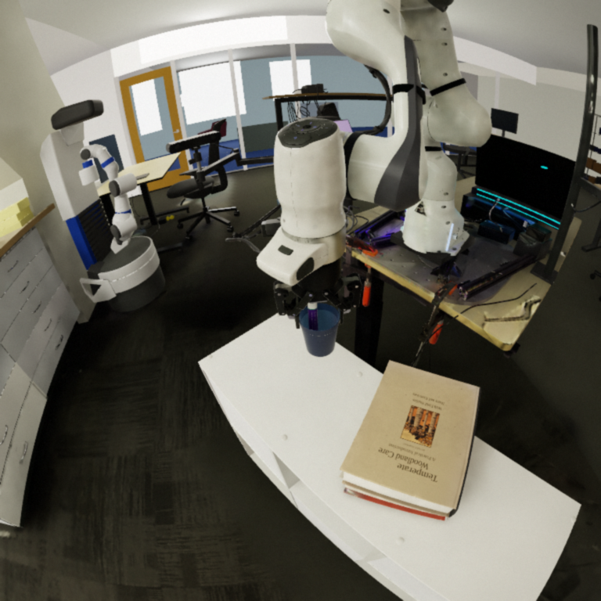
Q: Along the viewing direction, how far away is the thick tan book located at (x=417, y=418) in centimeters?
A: About 45.0 cm.
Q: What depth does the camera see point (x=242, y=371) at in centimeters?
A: About 69.0 cm.
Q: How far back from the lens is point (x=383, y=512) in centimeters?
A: About 41.0 cm.
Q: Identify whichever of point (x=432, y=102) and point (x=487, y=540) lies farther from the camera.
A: Point (x=432, y=102).
